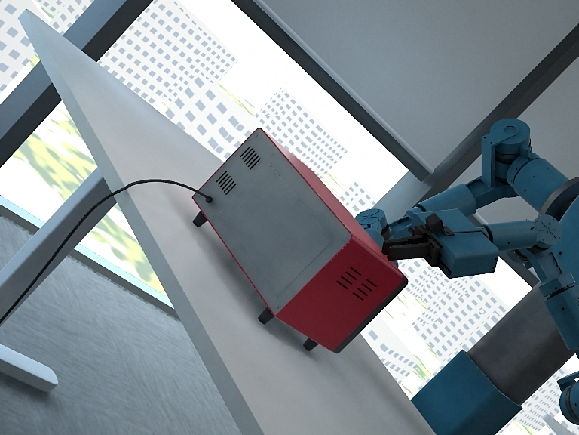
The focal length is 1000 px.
**Question:** Quick one: depth of the point at <473, 181>?
**Answer:** 244 centimeters.

**Question:** What's the camera depth reading for the toaster oven near <281, 199>?
**Answer:** 162 centimeters.

**Question:** Compute the depth of the point at <489, 402> in camera coordinates.
**Answer:** 211 centimeters.

**Question:** If you stretched a string from the point at <96, 15> straight to the toaster oven near <281, 199>, how long would it be?
**Answer:** 167 centimeters.

**Question:** How far are the point at <489, 402> and the point at <473, 181> from each other?
**Answer:** 58 centimeters.

**Question:** Which of these two is further from the camera: the point at <234, 197>, the point at <6, 347>?
**Answer:** The point at <6, 347>.

**Question:** Is the point at <152, 149> out past 100 centimeters from the camera? True or false?
**Answer:** True.

